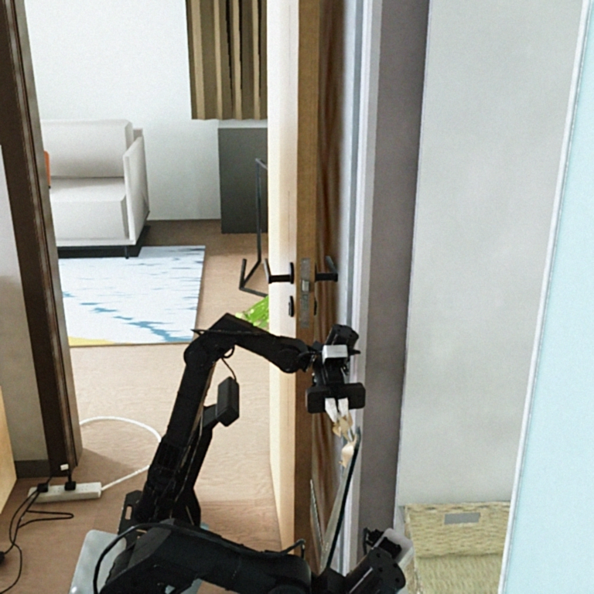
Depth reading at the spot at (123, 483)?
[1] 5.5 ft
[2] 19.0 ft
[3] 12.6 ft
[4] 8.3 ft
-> 4
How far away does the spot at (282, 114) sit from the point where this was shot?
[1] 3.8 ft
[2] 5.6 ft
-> 2
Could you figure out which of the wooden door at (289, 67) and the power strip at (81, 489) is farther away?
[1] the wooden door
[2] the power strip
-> 2
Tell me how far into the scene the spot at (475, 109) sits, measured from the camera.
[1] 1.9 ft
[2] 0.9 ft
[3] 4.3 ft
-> 3
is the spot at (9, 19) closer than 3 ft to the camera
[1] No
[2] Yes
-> 1
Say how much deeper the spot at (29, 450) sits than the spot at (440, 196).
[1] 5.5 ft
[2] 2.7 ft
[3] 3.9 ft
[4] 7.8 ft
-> 3
